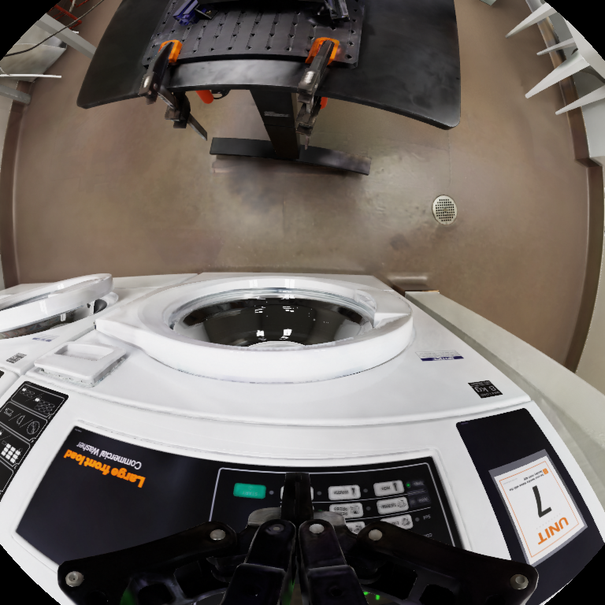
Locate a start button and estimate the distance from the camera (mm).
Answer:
(252, 488), 159 mm

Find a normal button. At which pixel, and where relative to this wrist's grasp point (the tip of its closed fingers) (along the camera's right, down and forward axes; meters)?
[387, 504], offset (0.063, 0.055, 0.039)

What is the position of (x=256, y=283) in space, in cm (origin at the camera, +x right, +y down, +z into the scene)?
(-12.2, -4.9, 69.9)

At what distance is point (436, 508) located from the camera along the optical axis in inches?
5.37

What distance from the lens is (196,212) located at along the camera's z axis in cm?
100.2

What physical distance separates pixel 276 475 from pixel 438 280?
1.122 m

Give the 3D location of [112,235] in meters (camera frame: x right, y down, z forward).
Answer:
(-0.906, -0.317, 1.019)

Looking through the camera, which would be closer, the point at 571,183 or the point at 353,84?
the point at 353,84

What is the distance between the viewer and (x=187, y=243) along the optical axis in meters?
1.037

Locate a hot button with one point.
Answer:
[392,487]

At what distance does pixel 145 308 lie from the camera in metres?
0.426

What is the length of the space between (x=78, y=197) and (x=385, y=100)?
147.3 cm

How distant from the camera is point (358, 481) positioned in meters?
0.166

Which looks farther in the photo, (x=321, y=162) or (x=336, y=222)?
(x=336, y=222)

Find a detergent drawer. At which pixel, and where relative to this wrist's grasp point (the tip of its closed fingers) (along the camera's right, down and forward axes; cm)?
(90,366), offset (-26.3, -0.9, 14.7)

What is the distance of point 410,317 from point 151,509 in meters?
0.422

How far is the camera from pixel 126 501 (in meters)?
0.128

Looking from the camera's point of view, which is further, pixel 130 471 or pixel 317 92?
pixel 317 92

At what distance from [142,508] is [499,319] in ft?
4.992

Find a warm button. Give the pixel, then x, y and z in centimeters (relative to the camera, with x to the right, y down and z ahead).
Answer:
(349, 491), at (3.4, 13.7, 15.9)

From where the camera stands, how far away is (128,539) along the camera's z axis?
0.333ft

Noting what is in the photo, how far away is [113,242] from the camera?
1027 mm
